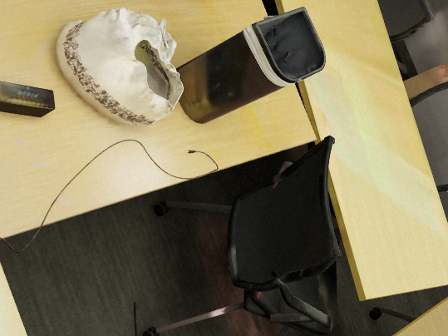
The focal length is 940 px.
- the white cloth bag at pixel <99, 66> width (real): 0.32 meters
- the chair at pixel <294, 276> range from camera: 3.17 meters
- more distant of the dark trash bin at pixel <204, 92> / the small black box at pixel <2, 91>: the dark trash bin
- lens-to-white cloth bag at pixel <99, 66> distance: 2.69 meters
